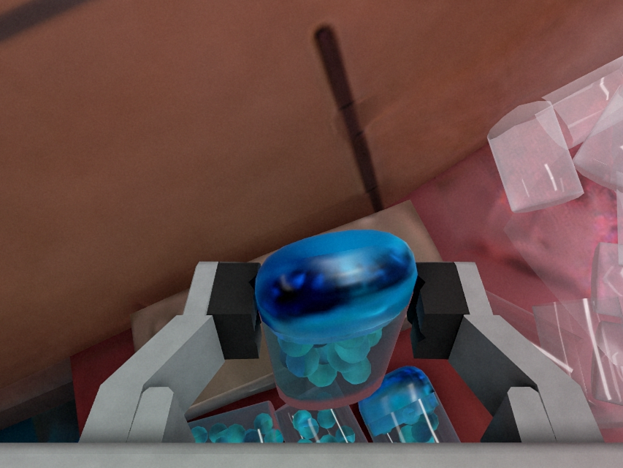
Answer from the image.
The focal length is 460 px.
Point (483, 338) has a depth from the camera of 9.2 centimetres.
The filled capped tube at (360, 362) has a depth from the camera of 11.7 centimetres.
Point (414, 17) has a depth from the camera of 16.1 centimetres.
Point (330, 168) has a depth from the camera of 21.2 centimetres.
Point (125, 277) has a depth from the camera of 22.9 centimetres.
